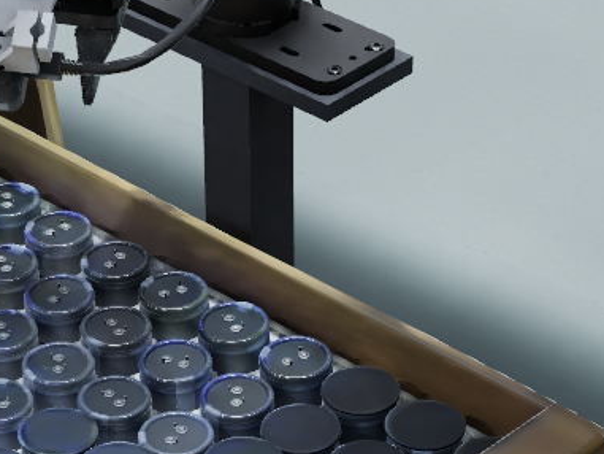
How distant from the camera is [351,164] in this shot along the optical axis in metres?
2.222

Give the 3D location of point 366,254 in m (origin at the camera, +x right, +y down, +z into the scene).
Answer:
(0.053, 0.023, 2.115)

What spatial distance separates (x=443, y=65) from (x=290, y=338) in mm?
1010

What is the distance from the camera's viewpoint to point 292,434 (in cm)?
128.3

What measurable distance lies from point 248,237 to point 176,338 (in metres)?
0.332

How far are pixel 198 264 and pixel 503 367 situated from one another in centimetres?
60.1

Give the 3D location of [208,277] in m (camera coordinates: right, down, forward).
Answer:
(-0.052, 0.028, 1.425)

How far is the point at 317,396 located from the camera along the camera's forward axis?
1335 millimetres

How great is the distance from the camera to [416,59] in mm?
2347

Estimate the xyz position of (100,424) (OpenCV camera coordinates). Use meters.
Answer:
(-0.102, 0.100, 1.301)

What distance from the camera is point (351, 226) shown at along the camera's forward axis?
214.9 cm

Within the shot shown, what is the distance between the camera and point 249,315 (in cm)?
137.3

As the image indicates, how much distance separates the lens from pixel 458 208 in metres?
2.155

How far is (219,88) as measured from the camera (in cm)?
166.7

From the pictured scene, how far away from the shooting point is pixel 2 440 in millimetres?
1301
